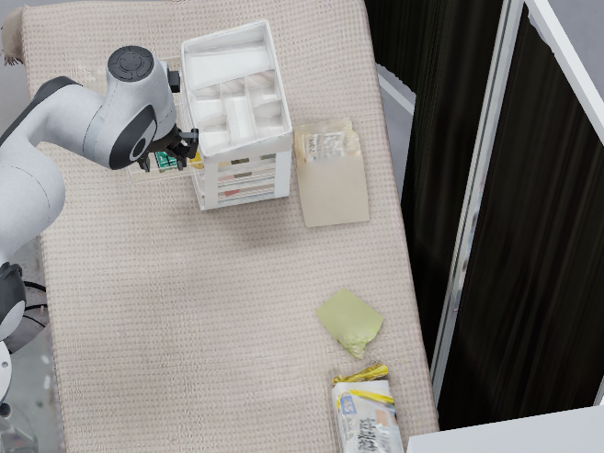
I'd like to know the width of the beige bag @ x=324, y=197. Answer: About 11 centimetres
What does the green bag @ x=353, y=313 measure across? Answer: About 10 centimetres
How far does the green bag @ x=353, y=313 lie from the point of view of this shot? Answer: About 441 centimetres
